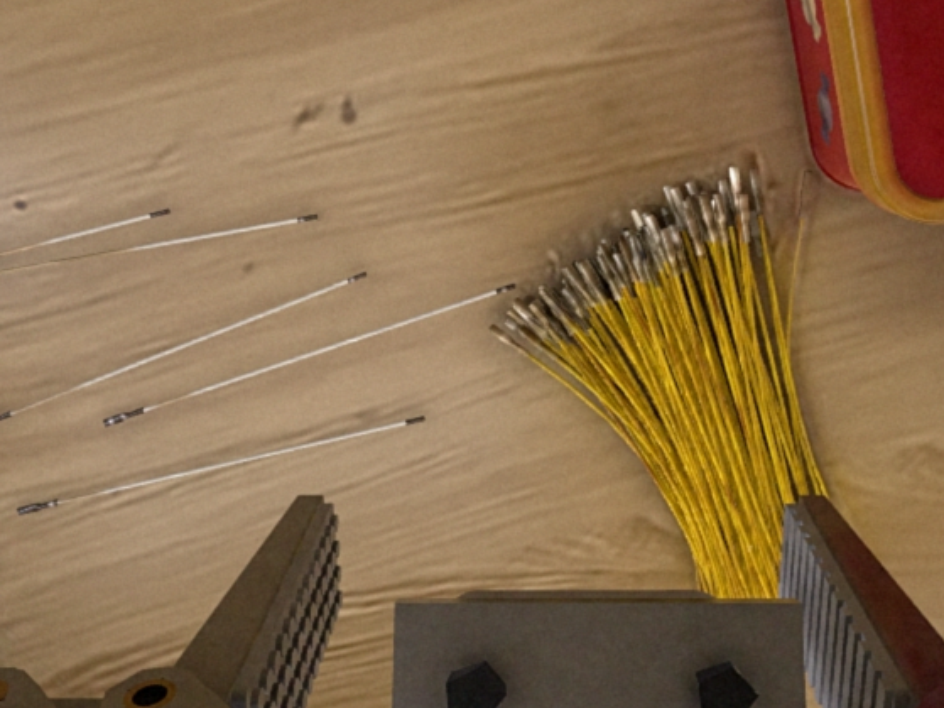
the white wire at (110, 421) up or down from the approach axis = down
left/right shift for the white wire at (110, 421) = left 0.135 m
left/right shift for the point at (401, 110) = left 0.043 m
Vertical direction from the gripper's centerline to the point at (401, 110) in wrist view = up
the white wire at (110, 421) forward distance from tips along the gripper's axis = 0.101 m
